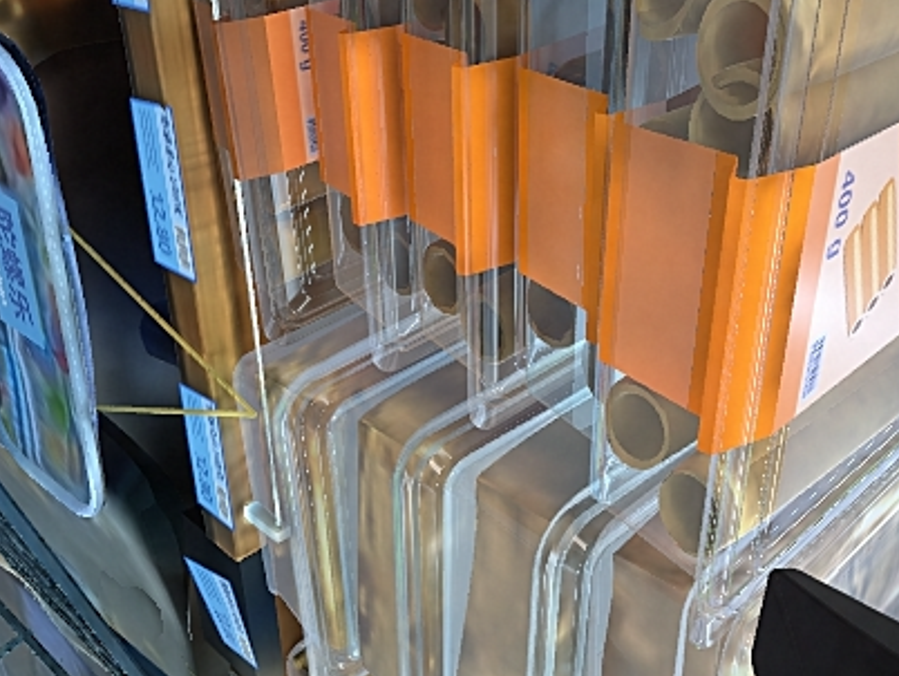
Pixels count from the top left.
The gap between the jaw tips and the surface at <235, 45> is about 31.2 centimetres.
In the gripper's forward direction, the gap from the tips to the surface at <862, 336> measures 15.9 centimetres.
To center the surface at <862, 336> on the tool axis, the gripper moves 13.8 centimetres right and 4.3 centimetres down.
